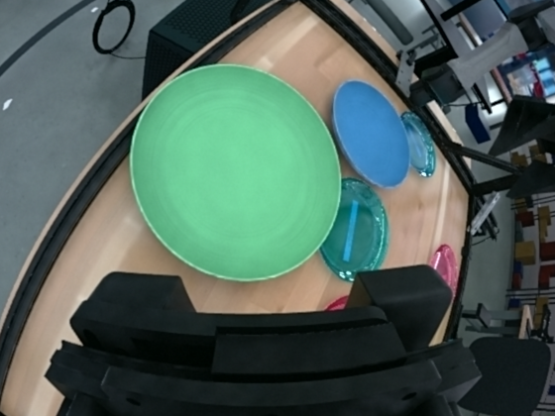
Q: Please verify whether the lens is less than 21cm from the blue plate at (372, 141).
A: no
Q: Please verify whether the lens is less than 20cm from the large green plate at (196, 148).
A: no
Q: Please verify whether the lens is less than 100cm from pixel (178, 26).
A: yes
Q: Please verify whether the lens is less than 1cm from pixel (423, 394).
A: no
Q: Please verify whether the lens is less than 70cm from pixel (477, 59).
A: yes
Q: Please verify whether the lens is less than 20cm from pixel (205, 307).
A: no
